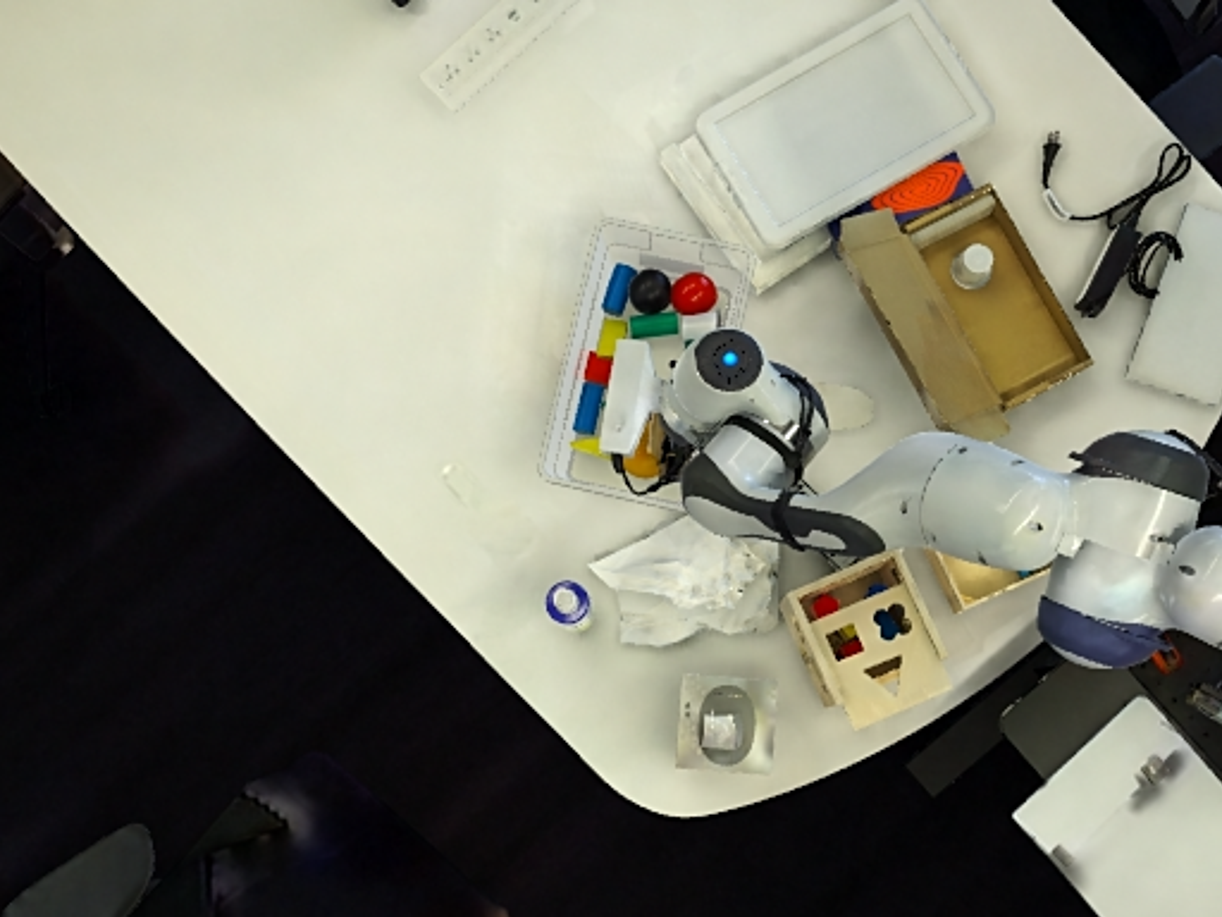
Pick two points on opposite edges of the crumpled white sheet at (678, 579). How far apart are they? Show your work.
True size: about 20.4 cm
Edge pixels: (616, 588), (777, 566)
Size in pixels = sqrt((777 - 616)^2 + (588 - 566)^2) = 162 px
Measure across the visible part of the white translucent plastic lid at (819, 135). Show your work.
True size: about 33.4 cm
Edge pixels: (727, 188), (959, 57)
Size in pixels = sqrt((959 - 727)^2 + (188 - 57)^2) = 266 px
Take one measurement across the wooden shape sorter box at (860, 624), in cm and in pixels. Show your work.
True size: about 17.5 cm
Edge pixels: (836, 571), (899, 711)
Size in pixels = sqrt((899 - 836)^2 + (711 - 571)^2) = 154 px
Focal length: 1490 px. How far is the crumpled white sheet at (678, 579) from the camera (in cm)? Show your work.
Distance = focal length * true size / size in pixels = 1490 * 20.4 / 162 = 187.6 cm
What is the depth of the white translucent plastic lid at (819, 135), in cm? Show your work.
Distance = focal length * true size / size in pixels = 1490 * 33.4 / 266 = 187.1 cm
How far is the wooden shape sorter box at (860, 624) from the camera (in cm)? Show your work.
Distance = focal length * true size / size in pixels = 1490 * 17.5 / 154 = 169.3 cm
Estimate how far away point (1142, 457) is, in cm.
129.2
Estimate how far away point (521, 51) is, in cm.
194.2
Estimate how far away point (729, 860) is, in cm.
255.2
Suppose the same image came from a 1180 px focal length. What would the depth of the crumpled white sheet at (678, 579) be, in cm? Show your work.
Distance = focal length * true size / size in pixels = 1180 * 20.4 / 162 = 148.6 cm
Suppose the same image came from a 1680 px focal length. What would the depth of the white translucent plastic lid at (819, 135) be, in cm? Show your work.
Distance = focal length * true size / size in pixels = 1680 * 33.4 / 266 = 210.9 cm
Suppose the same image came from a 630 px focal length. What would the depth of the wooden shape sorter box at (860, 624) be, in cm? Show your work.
Distance = focal length * true size / size in pixels = 630 * 17.5 / 154 = 71.6 cm
